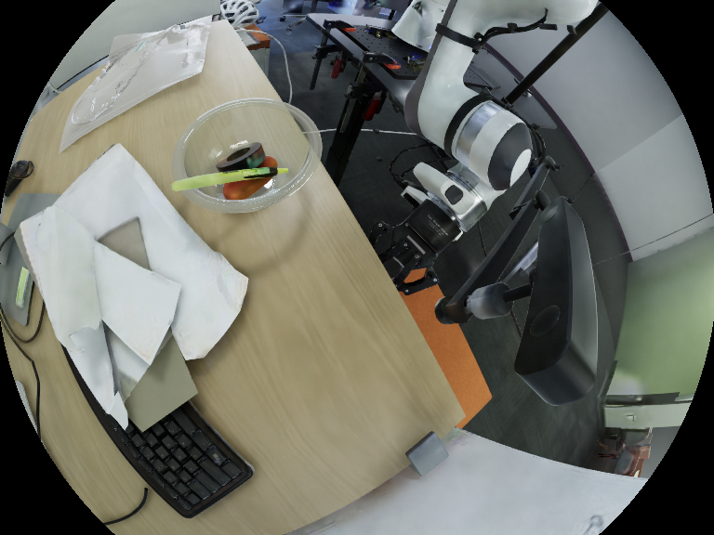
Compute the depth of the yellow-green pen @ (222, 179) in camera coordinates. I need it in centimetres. approx. 23 cm
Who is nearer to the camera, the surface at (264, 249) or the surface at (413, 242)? the surface at (264, 249)
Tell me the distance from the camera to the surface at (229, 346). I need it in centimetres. approx. 25 cm
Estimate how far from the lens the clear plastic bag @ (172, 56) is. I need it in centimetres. approx. 30 cm
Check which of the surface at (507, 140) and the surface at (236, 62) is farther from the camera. the surface at (236, 62)
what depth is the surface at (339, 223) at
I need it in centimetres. approx. 33 cm
